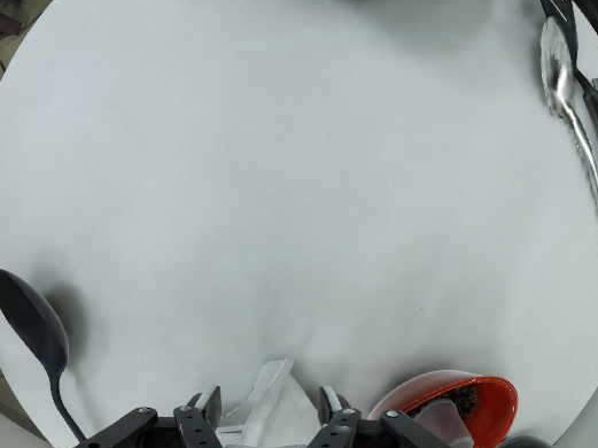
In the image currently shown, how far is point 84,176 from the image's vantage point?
7.16 inches

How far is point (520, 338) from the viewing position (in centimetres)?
23.4

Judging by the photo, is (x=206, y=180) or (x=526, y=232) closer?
(x=206, y=180)

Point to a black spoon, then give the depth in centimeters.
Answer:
(39, 327), 19.2 centimeters

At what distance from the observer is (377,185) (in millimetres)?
199

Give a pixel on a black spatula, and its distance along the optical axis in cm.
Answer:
[597,126], 19.4 cm

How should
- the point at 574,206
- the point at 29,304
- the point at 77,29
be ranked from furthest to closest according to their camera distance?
the point at 574,206 → the point at 29,304 → the point at 77,29

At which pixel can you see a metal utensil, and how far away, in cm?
[552, 64], 18.2 cm

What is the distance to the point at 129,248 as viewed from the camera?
19.4cm

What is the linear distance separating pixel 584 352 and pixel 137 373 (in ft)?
1.769

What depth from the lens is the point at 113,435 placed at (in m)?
0.077

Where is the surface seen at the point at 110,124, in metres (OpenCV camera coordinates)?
(-0.132, -0.073, 0.178)

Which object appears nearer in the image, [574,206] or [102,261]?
[102,261]

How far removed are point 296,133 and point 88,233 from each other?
0.555 feet

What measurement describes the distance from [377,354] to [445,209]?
12.4 cm

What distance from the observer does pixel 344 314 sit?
0.213 metres

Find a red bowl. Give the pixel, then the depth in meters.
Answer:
(502, 407), 0.196 meters

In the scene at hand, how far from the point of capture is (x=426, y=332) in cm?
22.2

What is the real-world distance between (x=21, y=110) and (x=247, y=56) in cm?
20.0

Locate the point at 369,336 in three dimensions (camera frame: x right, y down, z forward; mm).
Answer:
(55, 85, 218)

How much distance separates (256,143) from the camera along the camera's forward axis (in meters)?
0.189
